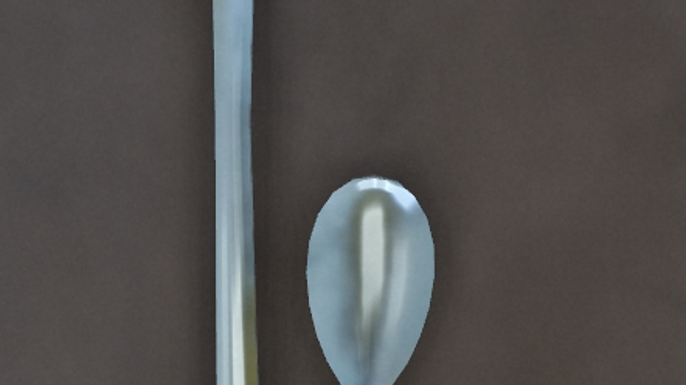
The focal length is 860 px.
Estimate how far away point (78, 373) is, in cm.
9.8
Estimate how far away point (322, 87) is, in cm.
9.4
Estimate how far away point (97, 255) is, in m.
0.096
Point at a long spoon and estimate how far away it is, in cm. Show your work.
Location: (365, 320)
Endpoints: (317, 331), (422, 331)
Span in pixels = 422 - 317 = 105 px
Real span ≈ 1.2 cm
Distance from the camera = focal length × real span / span in pixels = 860 × 1.2 / 105 = 9.8 cm
